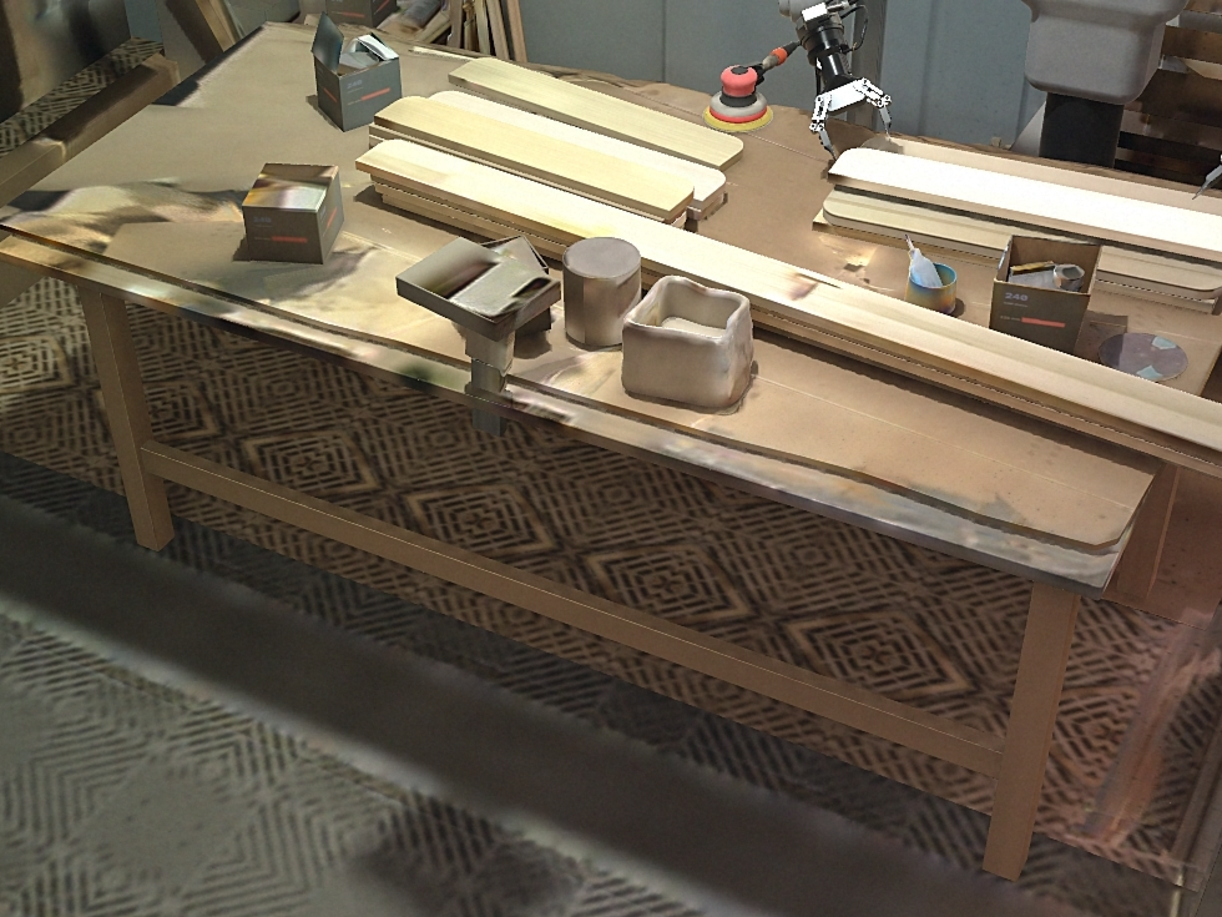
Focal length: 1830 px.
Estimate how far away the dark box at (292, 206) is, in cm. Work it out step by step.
True size ≈ 17.4 cm
Opposite edges: (290, 263), (295, 163)
Size in the image = √((295 − 290)² + (263 − 163)²) = 100 px
Depth = focal length × true size / size in the image = 1830 × 17.4 / 100 = 318.4 cm
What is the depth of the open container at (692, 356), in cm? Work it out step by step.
True size ≈ 17.9 cm
Opposite edges: (676, 400), (699, 283)
Size in the image = √((699 − 676)² + (400 − 283)²) = 119 px
Depth = focal length × true size / size in the image = 1830 × 17.9 / 119 = 275.3 cm
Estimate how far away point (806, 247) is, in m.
2.912
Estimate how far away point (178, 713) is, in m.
3.265
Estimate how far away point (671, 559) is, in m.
3.473
